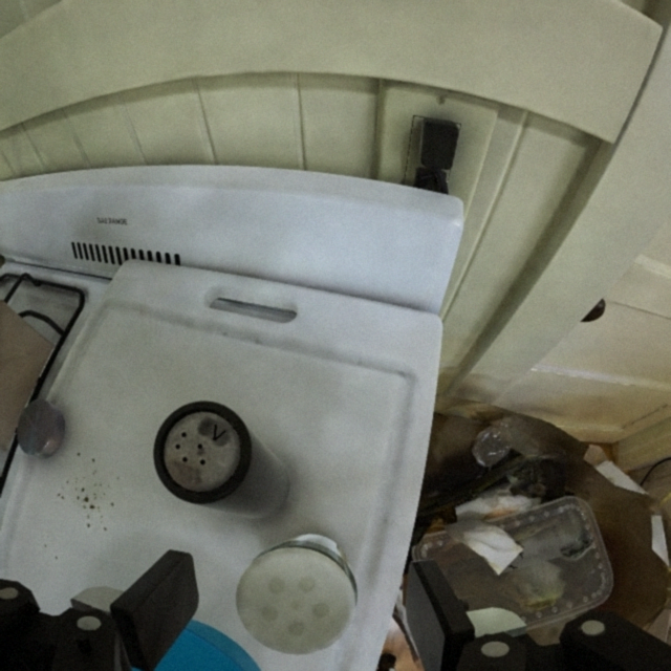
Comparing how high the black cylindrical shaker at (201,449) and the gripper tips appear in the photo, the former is higher.
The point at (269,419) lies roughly 5.0 in from the fingertips.
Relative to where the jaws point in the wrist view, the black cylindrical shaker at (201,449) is 1.5 in up.
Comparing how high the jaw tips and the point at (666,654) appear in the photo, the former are higher.
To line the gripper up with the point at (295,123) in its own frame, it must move 10.1 in up.
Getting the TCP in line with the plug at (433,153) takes 3.0 in to the right and 8.3 in up.
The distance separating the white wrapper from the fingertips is 12.9 in.
